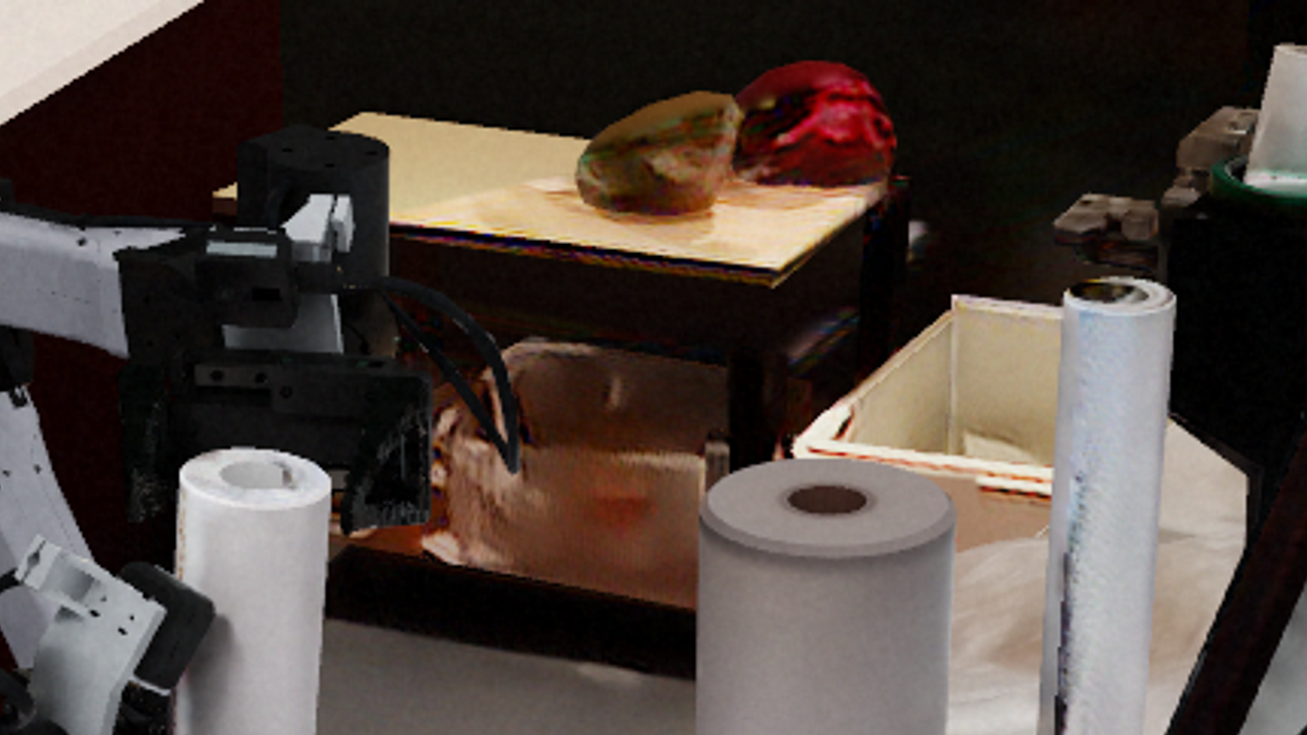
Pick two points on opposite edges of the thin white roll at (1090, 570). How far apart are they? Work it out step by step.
Actual span: about 5.3 cm
Opposite edges: (1046, 567), (1154, 575)
Apparent span = sqrt((1154 - 1046)^2 + (575 - 567)^2) = 108 px
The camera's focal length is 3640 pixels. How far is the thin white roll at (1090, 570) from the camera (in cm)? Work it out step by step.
Distance from the camera = focal length * actual span / apparent span = 3640 * 5.3 / 108 = 178.6 cm
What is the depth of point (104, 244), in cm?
177.1
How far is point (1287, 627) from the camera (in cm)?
145.0
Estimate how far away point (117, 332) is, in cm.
176.1
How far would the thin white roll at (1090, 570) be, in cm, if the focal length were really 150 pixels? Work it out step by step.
Distance from the camera = focal length * actual span / apparent span = 150 * 5.3 / 108 = 7.4 cm
